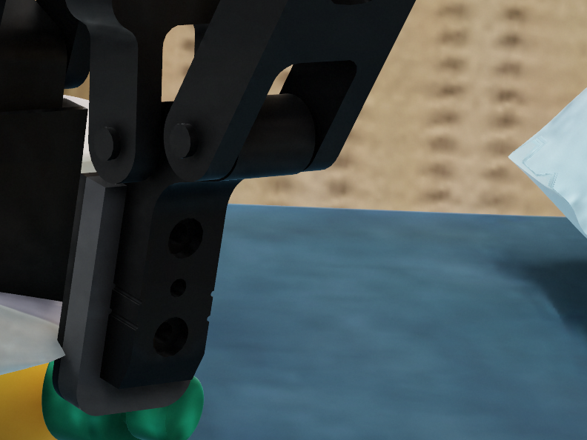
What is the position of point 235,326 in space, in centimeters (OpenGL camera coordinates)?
(-1.4, -2.6, -90.8)

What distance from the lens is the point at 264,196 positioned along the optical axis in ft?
4.992

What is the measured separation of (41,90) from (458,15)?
87.8cm

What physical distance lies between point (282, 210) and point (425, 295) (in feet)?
0.223

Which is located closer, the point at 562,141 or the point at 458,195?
the point at 562,141

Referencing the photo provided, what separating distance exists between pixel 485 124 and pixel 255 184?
10.6cm

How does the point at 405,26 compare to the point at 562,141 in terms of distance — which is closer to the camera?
the point at 562,141

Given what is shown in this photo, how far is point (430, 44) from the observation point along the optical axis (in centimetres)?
147.3

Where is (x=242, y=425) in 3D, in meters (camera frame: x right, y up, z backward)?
(-0.011, -0.047, -0.848)

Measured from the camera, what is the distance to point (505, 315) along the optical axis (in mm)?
933

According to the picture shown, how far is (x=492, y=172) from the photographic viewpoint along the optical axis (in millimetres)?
1477

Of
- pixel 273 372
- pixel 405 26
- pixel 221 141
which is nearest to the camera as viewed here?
pixel 221 141

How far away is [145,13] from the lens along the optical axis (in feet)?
1.802

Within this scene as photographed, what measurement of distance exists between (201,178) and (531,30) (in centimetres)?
92.3

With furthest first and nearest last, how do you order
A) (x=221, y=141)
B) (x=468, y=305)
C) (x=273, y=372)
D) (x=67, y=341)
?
1. (x=468, y=305)
2. (x=273, y=372)
3. (x=67, y=341)
4. (x=221, y=141)

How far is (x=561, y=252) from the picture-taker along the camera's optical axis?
983 mm

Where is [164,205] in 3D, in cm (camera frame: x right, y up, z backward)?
(-1.9, 0.2, -55.9)

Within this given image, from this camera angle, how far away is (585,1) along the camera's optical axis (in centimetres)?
144.2

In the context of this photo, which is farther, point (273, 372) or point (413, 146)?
point (413, 146)

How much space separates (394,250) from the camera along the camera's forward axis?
3.191 feet

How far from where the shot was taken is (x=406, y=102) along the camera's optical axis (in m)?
1.484

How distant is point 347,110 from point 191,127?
0.024 metres
